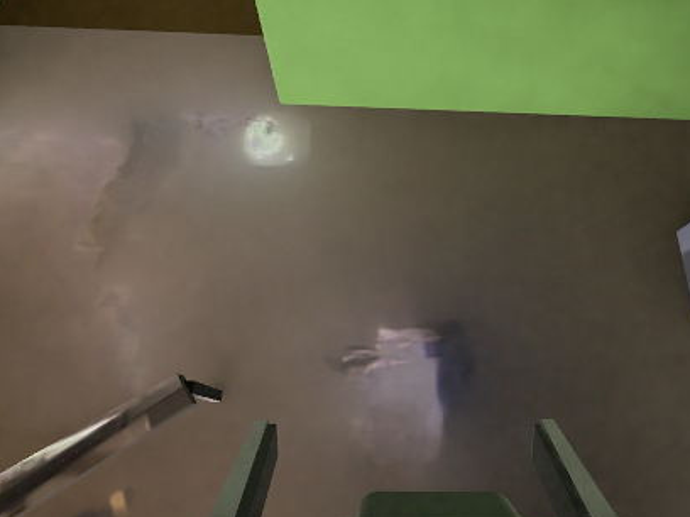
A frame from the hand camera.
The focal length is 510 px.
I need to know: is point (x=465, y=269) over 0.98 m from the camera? Yes.
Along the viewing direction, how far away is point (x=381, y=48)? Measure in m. From where the picture was taken, point (x=381, y=48) is about 1.25 m away.
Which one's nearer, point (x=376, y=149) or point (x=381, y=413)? Of the two, point (x=376, y=149) and point (x=381, y=413), the one nearest the camera is point (x=381, y=413).
